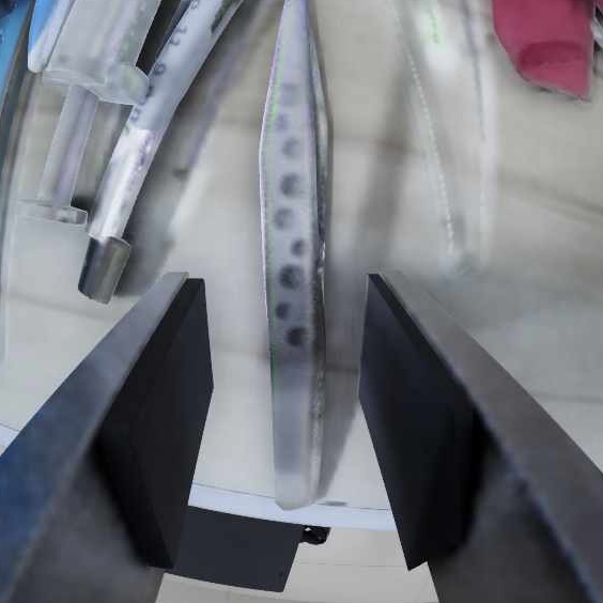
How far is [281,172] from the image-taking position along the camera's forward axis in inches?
2.62

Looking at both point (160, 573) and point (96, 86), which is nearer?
point (96, 86)

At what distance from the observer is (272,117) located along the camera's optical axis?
0.063m

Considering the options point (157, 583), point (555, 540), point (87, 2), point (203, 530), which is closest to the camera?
point (555, 540)

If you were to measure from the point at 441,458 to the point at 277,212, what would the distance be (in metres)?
0.049

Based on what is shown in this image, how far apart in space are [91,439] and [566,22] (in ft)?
0.408

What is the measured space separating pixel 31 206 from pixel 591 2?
14.8cm

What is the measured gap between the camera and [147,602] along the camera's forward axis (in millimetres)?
300

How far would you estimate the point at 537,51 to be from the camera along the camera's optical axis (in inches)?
2.77

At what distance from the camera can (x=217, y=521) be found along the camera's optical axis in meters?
0.635

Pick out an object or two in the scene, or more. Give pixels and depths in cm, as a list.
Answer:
- translucent syringe (104, 29): 5.8 cm
- tweezers (297, 120): 6.4 cm

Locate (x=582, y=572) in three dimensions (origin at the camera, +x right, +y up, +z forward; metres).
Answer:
(0.017, -0.017, 0.017)

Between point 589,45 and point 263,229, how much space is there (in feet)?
0.332

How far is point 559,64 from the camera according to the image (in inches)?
2.93

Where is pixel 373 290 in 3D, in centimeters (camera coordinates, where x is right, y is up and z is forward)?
(1.2, 0.2, 6.4)

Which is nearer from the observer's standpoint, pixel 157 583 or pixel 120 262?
pixel 120 262

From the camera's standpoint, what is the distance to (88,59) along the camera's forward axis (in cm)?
5.9

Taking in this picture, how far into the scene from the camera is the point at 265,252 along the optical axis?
7.1cm
